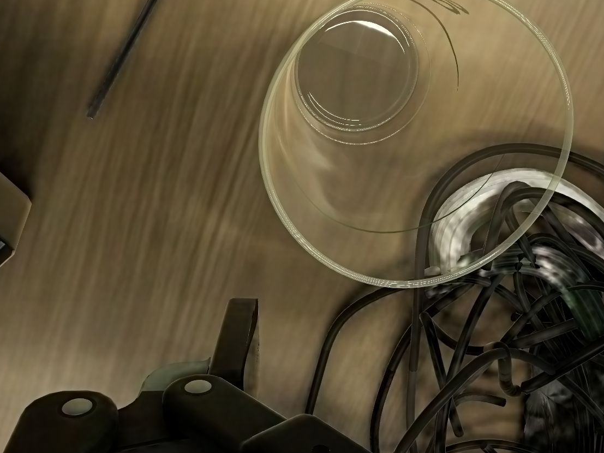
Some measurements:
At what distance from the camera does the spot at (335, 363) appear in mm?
358mm
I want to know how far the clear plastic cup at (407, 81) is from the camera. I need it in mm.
300mm
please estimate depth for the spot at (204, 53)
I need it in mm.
286mm
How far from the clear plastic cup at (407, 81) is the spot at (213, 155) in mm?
94mm
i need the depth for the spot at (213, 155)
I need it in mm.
305mm
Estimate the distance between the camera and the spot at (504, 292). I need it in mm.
322mm
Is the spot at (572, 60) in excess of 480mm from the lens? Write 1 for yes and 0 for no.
0
